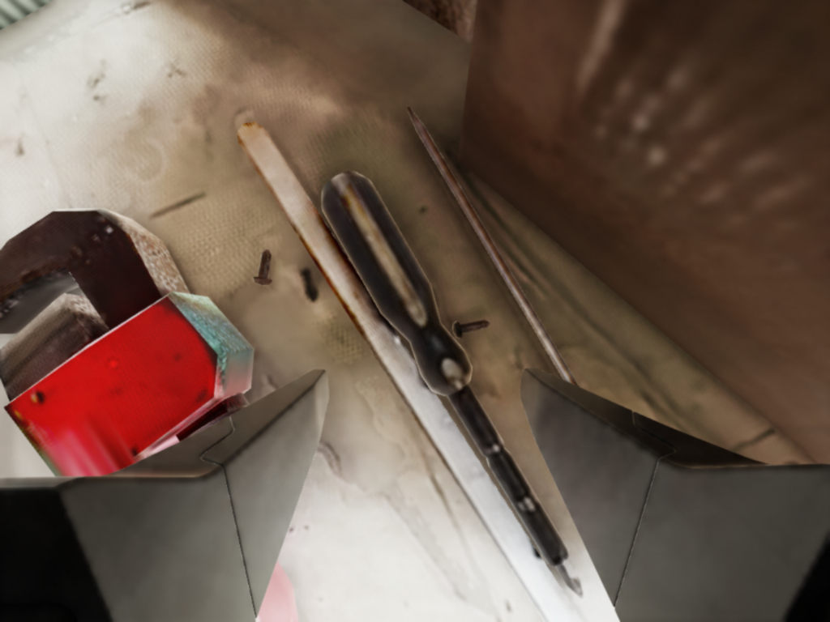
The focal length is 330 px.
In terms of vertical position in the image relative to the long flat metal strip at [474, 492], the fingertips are further up.
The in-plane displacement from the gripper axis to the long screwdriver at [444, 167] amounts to 0.01 m to the right and 0.07 m up.
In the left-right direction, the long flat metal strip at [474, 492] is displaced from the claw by 0.02 m to the right.
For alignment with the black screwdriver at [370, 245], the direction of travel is left.
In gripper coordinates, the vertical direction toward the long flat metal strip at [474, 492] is down.
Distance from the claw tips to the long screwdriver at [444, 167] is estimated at 0.08 m.
